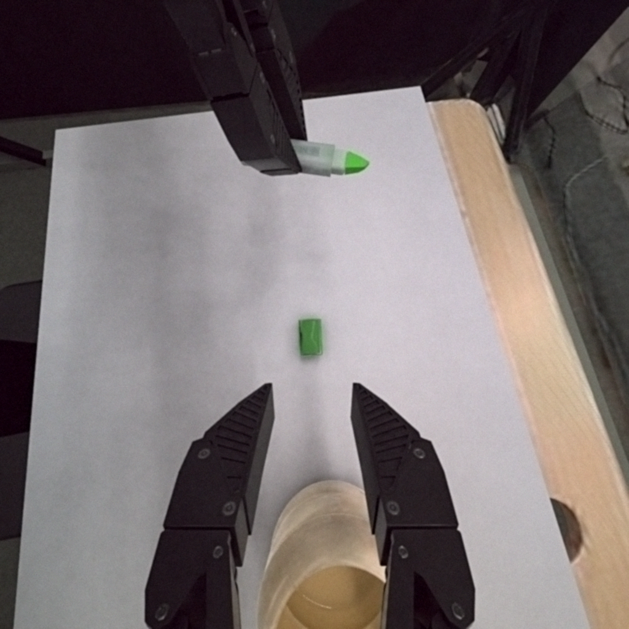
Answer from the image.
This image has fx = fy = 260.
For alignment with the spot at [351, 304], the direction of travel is right.
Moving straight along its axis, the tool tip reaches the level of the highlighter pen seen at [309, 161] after 102 mm.
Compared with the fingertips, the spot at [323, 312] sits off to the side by 11 mm right.
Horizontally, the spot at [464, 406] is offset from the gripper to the right.
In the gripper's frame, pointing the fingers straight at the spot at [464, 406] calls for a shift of 156 mm right and 79 mm down.
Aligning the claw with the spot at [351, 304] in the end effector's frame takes 43 mm right and 10 mm up.
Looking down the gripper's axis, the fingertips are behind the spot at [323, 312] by 137 mm.
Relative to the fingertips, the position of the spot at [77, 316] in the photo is higher.
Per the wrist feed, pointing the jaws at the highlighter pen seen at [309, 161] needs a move up.
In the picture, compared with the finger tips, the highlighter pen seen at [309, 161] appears higher.
